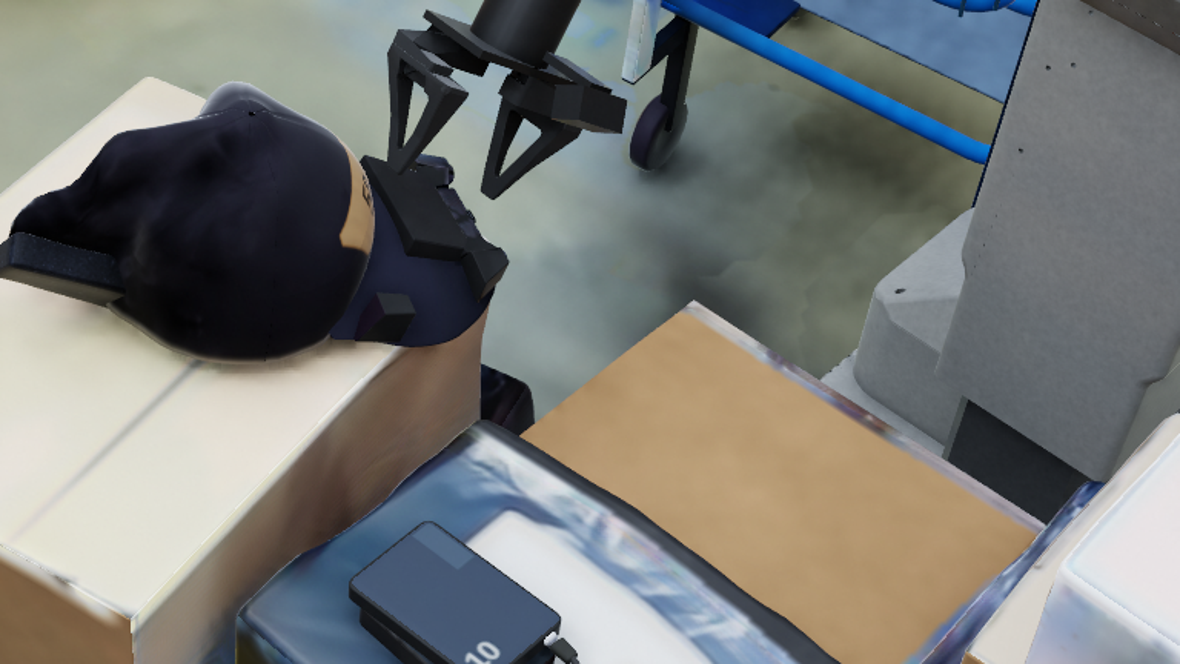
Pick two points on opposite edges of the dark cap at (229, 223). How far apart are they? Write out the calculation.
Actual size ≈ 28.1 cm
Edges: (84, 169), (479, 318)
Apparent size = √((479 − 84)² + (318 − 169)²) = 422 px
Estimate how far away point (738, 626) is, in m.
1.353
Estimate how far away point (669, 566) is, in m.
1.375
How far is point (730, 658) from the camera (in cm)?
133.6
